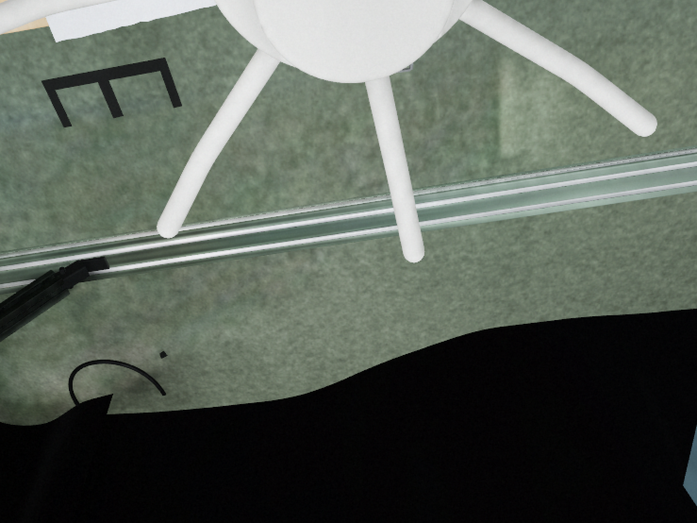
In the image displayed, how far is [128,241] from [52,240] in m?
0.142

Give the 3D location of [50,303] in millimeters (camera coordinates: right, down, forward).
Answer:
(-521, 73, 1443)

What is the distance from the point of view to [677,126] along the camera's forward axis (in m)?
1.379

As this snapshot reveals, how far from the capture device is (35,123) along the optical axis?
1.321m

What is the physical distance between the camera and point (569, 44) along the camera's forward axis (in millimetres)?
1274

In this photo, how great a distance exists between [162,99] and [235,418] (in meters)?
0.740

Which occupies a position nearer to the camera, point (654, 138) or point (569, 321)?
point (654, 138)

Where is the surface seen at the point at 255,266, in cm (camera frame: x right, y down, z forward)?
(-17.3, 1.0, 153.9)

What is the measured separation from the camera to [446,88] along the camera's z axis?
1313mm

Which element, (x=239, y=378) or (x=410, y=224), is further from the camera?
(x=239, y=378)

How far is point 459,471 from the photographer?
1.431m

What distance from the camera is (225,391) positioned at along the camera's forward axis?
1767mm

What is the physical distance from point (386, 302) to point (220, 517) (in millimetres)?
511

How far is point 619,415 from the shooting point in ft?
4.690

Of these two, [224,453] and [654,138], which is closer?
[654,138]

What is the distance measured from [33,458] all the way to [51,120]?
0.760 m

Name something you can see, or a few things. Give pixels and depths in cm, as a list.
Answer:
- white stand (389, 9): 10.5 cm

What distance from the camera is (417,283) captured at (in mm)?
1584
